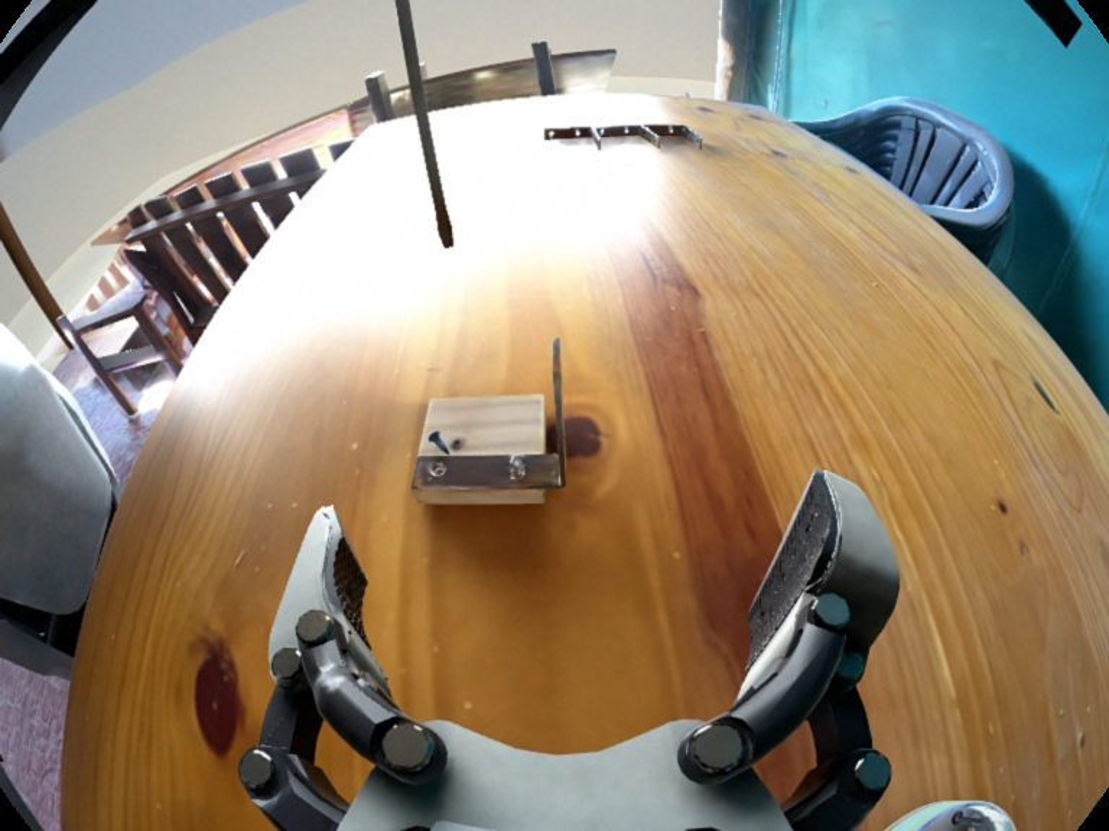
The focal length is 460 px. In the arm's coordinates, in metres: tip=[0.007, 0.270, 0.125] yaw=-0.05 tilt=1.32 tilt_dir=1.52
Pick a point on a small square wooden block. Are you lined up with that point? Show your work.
Small square wooden block: at (470, 433)
Where the gripper would land if lowered straight down: (569, 550)
Gap right in the image ≈ -0.041 m
Gap up in the image ≈ 0.048 m
Image right, in the arm's axes = (cos(yaw), sin(yaw)) = (cos(-0.05), sin(-0.05)) = (0.999, -0.050)
Image up, in the arm's axes = (-sin(yaw), cos(yaw)) = (0.050, 0.999)
Move = gap right · image right + gap up · image up = -0.041 · (0.999, -0.050) + 0.048 · (0.050, 0.999) = (-0.039, 0.050) m
Target = tip + move = (0.007, 0.270) + (-0.039, 0.050) = (-0.032, 0.320) m
Distance to move = √((-0.039)² + 0.050²) = 0.063 m
Lined up (within 0.02 m)? 0.063 ≥ 0.02, so no
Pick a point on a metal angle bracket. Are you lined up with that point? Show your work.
Metal angle bracket: at (478, 468)
Where the gripper would land if lowered straight down: (569, 550)
Gap right in the image ≈ -0.036 m
Gap up in the image ≈ 0.029 m
Image right, in the arm's axes = (cos(yaw), sin(yaw)) = (cos(-0.05), sin(-0.05)) = (0.999, -0.050)
Image up, in the arm's axes = (-sin(yaw), cos(yaw)) = (0.050, 0.999)
Move = gap right · image right + gap up · image up = -0.036 · (0.999, -0.050) + 0.029 · (0.050, 0.999) = (-0.035, 0.031) m
Target = tip + move = (0.007, 0.270) + (-0.035, 0.031) = (-0.028, 0.301) m
Distance to move = √((-0.035)² + 0.031²) = 0.047 m
Lined up (within 0.02 m)? 0.047 ≥ 0.02, so no
